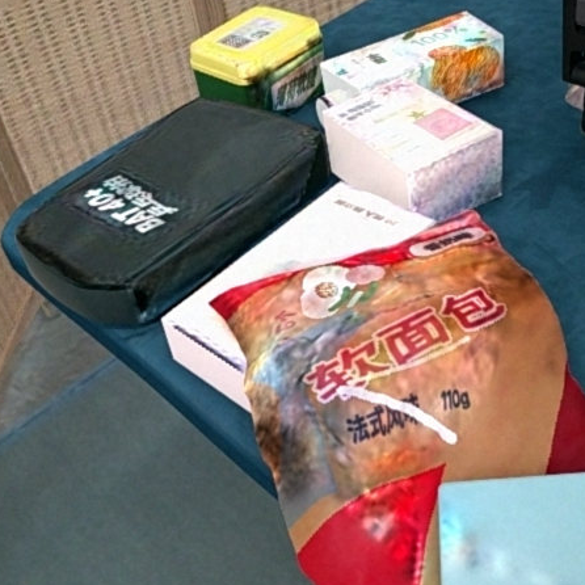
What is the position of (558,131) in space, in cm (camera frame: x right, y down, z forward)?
(18.8, -11.4, 60.2)

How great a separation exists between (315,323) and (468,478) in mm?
102

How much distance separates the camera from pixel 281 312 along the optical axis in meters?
0.43

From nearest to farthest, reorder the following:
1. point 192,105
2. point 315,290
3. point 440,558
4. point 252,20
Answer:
point 440,558
point 315,290
point 192,105
point 252,20

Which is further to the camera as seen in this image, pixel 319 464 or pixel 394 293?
pixel 394 293

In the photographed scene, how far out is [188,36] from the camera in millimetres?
1628

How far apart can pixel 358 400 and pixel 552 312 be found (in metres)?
0.11

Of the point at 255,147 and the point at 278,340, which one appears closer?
the point at 278,340

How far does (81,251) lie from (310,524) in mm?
240

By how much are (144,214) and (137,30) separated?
3.675 feet

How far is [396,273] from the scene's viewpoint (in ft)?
1.44

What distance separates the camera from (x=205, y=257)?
52.3 cm

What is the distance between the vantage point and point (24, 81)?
1463 mm

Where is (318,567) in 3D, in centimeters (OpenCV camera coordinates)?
(1.1, 11.7, 36.0)

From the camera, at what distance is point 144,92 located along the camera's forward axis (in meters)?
1.62

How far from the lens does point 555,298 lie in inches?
18.95

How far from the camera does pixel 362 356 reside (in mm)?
399
